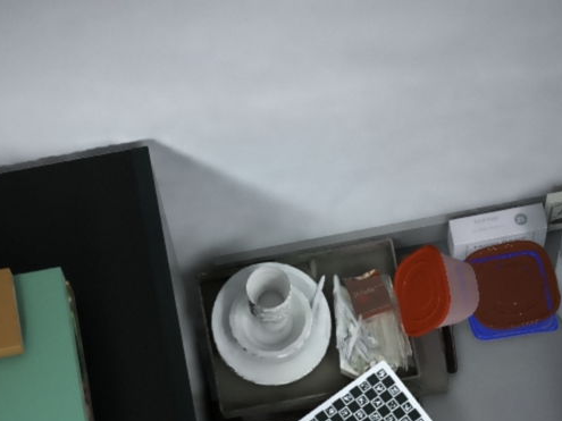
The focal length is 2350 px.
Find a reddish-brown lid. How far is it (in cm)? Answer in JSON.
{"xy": [505, 303], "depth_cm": 446.8}
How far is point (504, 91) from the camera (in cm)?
398.6
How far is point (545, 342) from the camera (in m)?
4.529
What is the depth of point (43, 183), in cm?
388.3
